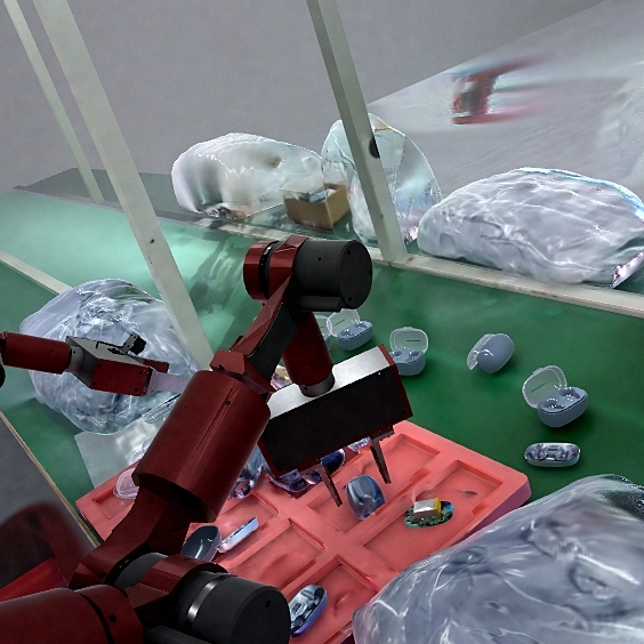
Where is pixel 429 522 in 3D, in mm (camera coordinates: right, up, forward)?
(113, -209, 826)

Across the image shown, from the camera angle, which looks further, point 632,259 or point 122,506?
point 632,259

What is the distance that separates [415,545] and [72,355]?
1.856 feet

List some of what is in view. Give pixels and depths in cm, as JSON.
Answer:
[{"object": "circuit board", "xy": [425, 514], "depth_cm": 83.4}, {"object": "clear bag", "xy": [238, 190], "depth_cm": 233.2}, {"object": "closed glossy case", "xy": [360, 496], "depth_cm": 88.0}, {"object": "open earbud case", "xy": [556, 402], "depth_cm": 94.2}]

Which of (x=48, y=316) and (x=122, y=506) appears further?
(x=48, y=316)

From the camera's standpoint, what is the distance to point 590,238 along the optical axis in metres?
1.27

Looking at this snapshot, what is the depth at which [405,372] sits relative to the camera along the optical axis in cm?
116.0

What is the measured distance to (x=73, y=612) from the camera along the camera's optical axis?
0.42 meters

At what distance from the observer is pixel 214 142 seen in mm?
2546

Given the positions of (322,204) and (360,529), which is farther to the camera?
(322,204)

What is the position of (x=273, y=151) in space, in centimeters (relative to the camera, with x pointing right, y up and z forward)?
(-14.4, 50.6, 237.1)

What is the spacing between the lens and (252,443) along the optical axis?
24.19 inches

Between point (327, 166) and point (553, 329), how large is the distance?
78.5 centimetres

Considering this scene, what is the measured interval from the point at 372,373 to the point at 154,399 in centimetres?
62.2

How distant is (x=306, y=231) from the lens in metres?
2.03

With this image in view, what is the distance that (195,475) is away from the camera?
570 mm

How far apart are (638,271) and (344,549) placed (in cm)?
72.2

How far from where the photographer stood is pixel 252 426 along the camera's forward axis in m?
0.61
